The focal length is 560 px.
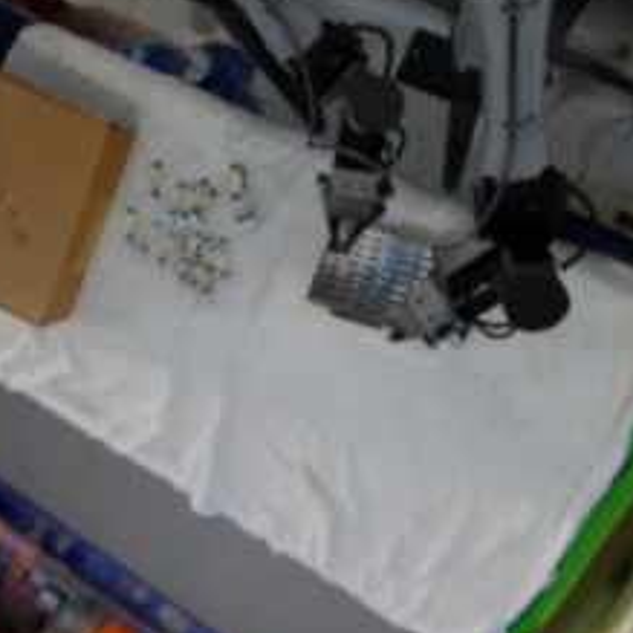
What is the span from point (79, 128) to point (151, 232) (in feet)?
0.639

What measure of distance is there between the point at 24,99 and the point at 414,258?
0.656 m

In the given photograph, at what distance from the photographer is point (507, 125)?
48.9 cm

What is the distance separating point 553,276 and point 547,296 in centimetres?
2.0

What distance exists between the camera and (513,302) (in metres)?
0.526

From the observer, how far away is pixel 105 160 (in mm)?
868

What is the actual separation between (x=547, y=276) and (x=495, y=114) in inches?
5.88

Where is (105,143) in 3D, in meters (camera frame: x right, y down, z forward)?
(-0.329, -0.277, 0.846)

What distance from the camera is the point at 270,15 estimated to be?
56.8 cm

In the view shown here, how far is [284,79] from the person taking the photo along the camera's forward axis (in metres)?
1.308

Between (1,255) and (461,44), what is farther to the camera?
(1,255)

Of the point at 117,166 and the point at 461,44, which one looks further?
the point at 117,166

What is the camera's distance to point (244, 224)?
0.898 m

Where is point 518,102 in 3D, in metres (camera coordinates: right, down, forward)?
(0.171, -0.186, 0.479)

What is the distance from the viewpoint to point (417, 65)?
82.2 centimetres

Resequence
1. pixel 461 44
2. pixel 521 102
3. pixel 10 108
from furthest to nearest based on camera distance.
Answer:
1. pixel 10 108
2. pixel 461 44
3. pixel 521 102

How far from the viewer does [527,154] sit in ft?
1.678
